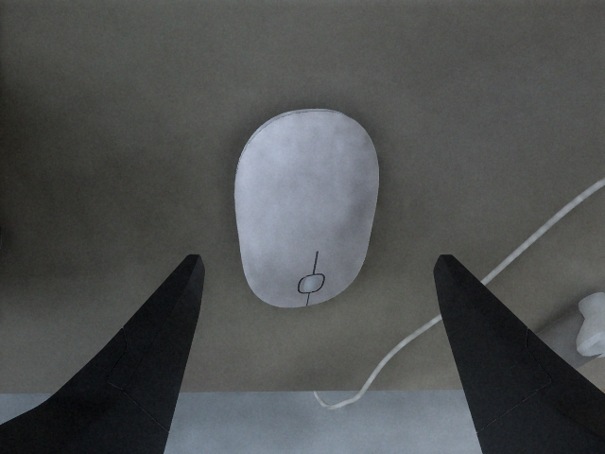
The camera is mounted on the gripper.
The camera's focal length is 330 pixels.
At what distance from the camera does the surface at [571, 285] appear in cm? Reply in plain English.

About 25.4 centimeters.

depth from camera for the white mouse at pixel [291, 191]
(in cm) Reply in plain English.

10.8 centimeters, roughly.

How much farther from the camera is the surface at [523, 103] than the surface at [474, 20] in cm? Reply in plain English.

That's about 2.6 centimeters.

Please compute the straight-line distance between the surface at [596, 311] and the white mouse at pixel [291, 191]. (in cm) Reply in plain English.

Looks like 28.4 centimeters.

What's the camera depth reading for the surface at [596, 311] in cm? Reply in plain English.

It's roughly 25.4 centimeters from the lens.

